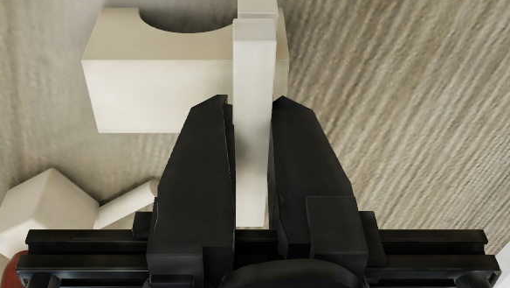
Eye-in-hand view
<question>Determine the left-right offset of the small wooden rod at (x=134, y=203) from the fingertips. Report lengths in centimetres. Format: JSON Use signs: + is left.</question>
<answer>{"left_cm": 4.7}</answer>
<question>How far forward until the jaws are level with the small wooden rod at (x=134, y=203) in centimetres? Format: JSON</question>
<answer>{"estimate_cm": 3.6}</answer>
